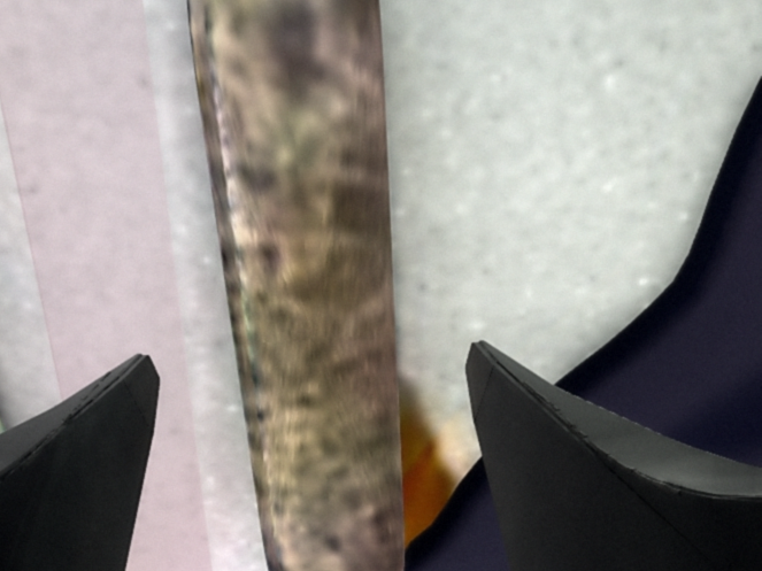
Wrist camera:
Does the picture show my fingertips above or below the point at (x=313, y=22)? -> The fingertips appear below the point at (x=313, y=22) in the picture.
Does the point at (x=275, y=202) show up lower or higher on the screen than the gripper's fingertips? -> In the picture, the point at (x=275, y=202) appears higher than the gripper's fingertips.
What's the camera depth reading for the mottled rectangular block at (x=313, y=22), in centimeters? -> The mottled rectangular block appears at a camera distance of 16.6 cm.
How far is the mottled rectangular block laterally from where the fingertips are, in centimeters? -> The lateral shift required before the jaws line up with the mottled rectangular block is 0.2 cm to the right.
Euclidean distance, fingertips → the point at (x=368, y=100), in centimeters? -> Measured at the fingertips, my distance to the point at (x=368, y=100) is 6.9 cm.
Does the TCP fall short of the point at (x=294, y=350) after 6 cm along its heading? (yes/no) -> no
